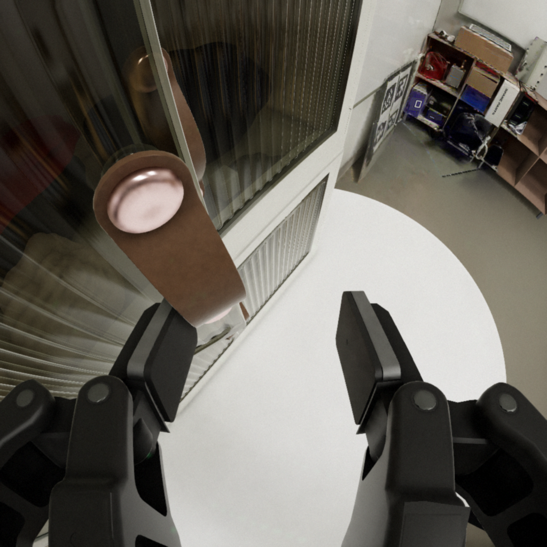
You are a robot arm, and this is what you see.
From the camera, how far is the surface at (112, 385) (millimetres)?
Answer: The surface at (112, 385) sits about 46 millimetres away.
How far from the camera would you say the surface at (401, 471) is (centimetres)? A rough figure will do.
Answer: Close to 3 centimetres.
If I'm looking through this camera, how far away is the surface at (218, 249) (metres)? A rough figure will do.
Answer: Around 0.07 metres.
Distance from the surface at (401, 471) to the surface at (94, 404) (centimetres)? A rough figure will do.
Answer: Looks like 5 centimetres.
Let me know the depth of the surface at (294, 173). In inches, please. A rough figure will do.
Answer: The camera is 10 inches from the surface at (294, 173).
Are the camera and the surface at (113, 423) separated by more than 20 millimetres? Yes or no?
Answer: Yes
